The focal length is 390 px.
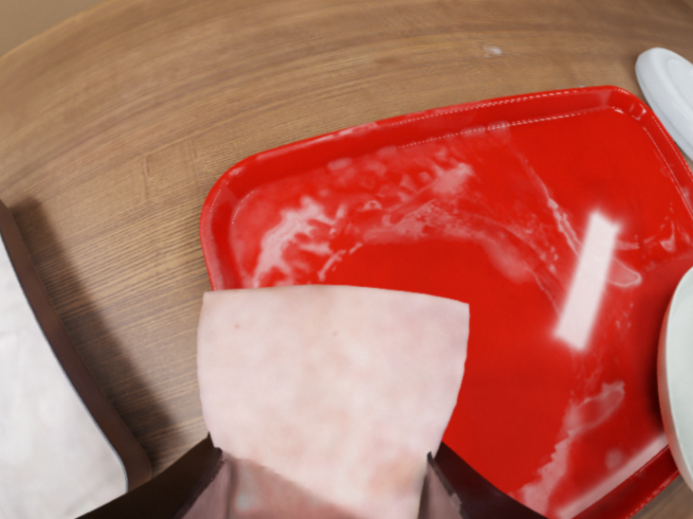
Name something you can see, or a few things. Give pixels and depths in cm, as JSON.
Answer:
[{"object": "white plate", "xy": [658, 69], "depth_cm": 28.9}, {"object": "rectangular pan", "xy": [10, 466], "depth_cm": 15.9}]

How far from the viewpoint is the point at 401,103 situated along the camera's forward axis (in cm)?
27.2

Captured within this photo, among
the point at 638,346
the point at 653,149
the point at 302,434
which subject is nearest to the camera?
the point at 302,434

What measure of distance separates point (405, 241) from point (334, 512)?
0.182 metres

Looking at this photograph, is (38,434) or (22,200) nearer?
(38,434)

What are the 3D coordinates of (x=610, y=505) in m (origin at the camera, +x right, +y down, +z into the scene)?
(0.172, 0.151, 0.173)

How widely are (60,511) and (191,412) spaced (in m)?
0.116

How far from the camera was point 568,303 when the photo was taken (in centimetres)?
22.2

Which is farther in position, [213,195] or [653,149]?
[653,149]

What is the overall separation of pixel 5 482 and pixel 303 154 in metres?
0.300

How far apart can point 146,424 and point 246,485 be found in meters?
0.164

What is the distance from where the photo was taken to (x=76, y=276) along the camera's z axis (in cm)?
21.5

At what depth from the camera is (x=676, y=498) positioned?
0.178 metres

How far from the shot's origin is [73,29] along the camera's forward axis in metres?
0.311

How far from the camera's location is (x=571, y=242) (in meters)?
0.237

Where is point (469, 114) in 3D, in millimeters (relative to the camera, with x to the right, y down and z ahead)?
(88, -103, 254)

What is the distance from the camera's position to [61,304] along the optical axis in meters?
0.208

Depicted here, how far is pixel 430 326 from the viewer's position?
7.3 cm
